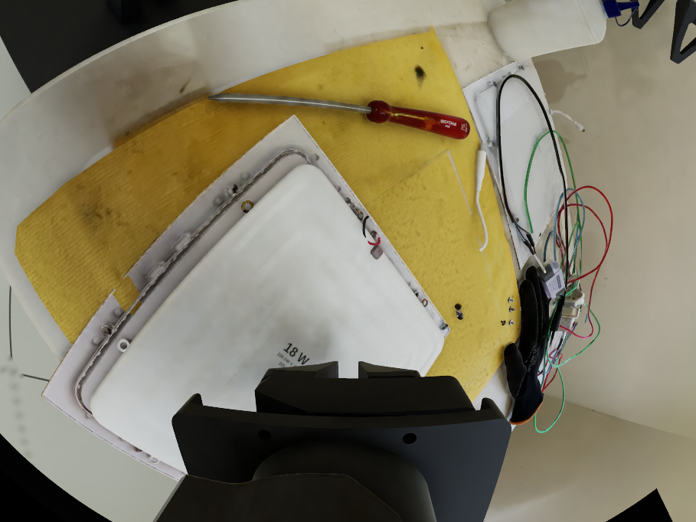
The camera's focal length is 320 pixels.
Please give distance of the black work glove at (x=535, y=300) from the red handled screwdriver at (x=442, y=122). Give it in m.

0.260 metres

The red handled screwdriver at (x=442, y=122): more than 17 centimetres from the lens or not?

yep

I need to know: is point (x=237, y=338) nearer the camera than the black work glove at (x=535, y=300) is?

yep

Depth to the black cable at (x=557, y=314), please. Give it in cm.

38.4 centimetres

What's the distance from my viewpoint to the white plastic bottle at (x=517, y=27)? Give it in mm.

266 millimetres

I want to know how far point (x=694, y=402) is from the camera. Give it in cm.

44.5 centimetres

